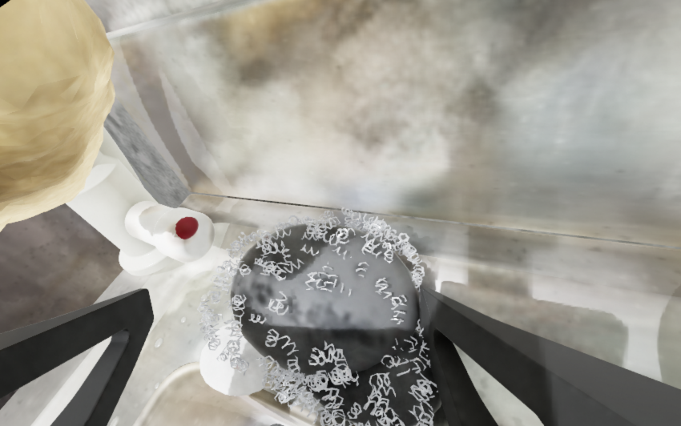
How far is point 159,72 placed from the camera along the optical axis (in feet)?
0.508

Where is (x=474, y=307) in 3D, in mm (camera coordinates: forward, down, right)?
(141, 40, 56)

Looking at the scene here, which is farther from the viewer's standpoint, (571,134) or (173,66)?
(173,66)

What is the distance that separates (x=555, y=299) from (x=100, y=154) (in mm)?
222

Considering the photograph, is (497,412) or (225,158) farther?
(225,158)

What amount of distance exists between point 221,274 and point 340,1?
15.9 cm

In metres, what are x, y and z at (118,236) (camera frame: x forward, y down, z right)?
(0.170, 0.013, -0.127)

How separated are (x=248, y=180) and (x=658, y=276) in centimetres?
19.9

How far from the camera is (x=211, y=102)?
158mm

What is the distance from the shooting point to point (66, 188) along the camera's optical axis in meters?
0.099

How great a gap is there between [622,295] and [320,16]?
0.496 ft

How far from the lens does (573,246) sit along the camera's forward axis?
14.4 cm

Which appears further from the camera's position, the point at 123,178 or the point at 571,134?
the point at 123,178

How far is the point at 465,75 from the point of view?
109 mm

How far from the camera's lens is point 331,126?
0.145m

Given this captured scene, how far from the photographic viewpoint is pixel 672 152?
4.23 inches

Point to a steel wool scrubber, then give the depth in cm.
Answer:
(341, 276), 11.2 cm

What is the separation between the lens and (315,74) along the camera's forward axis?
0.127 metres
